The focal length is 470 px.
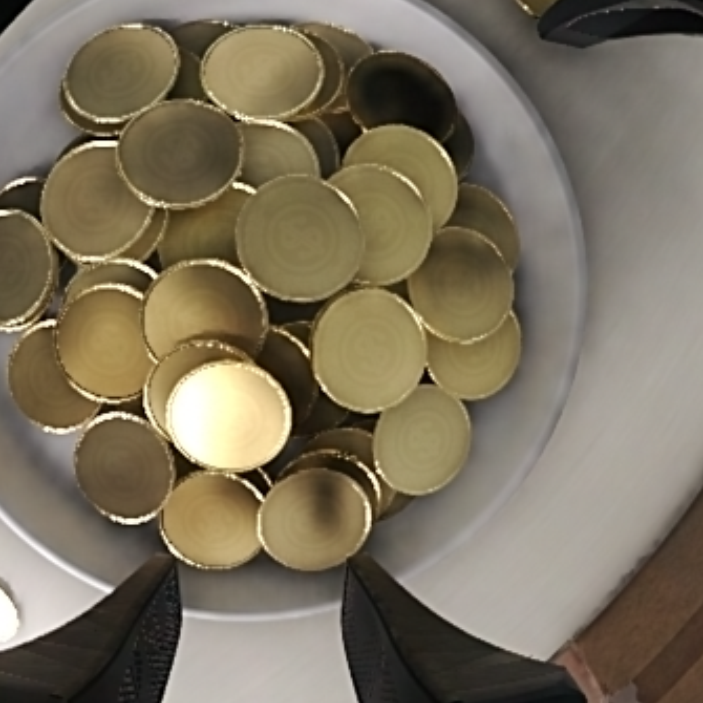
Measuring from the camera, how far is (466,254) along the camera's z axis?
0.438 ft

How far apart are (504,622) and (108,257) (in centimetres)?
19.5

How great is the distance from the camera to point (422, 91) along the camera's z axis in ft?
0.409

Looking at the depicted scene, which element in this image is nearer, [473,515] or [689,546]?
[473,515]

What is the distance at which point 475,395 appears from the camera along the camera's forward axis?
140 millimetres

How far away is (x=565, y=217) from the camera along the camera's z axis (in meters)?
0.129

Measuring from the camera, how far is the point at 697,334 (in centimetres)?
16.8

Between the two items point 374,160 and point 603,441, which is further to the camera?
point 603,441

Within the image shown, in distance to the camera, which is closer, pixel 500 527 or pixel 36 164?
pixel 36 164

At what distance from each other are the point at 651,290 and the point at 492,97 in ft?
0.311

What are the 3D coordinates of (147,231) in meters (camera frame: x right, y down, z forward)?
(-0.052, -0.033, 0.113)

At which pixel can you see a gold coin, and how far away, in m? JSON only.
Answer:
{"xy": [292, 525], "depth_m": 0.127}

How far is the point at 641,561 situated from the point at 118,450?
22.6cm

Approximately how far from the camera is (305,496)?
0.415 feet

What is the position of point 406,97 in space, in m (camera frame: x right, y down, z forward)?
(0.019, -0.074, 0.124)

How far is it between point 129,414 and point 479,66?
0.144 metres

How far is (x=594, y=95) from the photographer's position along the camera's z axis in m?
0.146

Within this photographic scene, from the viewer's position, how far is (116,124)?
0.108 m
